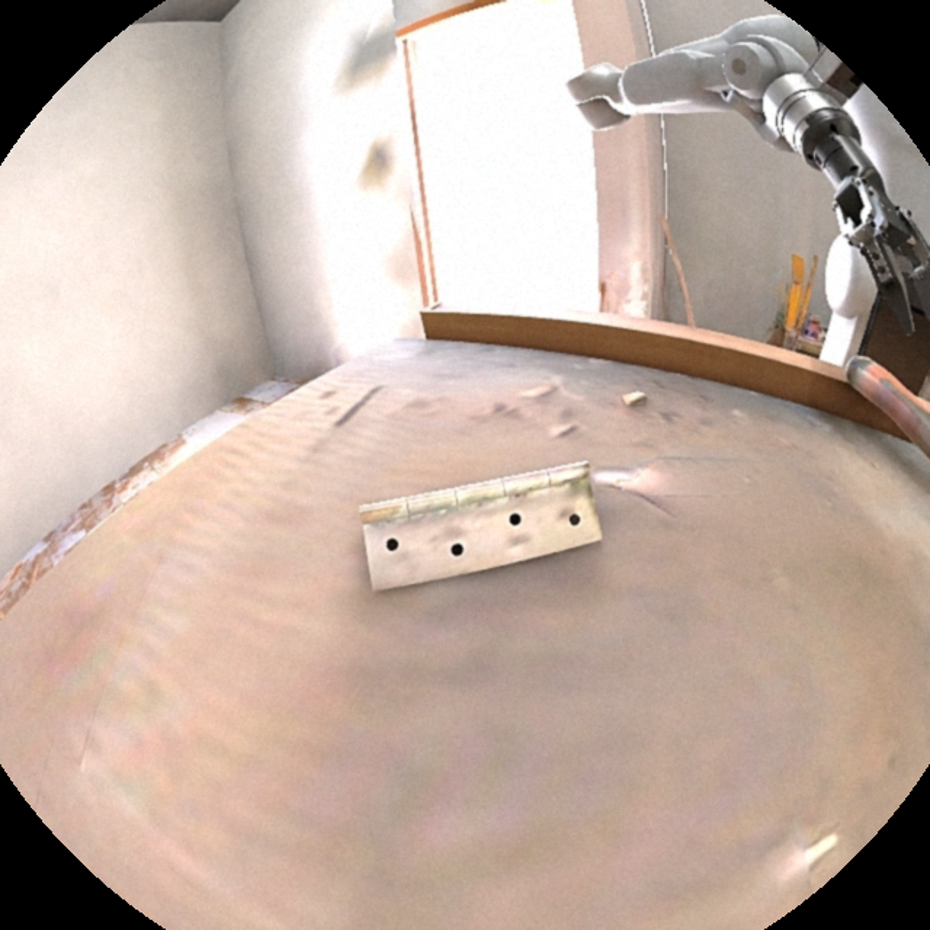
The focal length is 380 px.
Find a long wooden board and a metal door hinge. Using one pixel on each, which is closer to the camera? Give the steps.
Long wooden board: pixel (452, 323), depth ≈ 39.5 cm
Metal door hinge: pixel (544, 525), depth ≈ 15.6 cm
Comparison: 15.6 < 39.5
Answer: metal door hinge
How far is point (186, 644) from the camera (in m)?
0.123
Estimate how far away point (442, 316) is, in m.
0.395
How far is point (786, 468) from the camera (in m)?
0.178
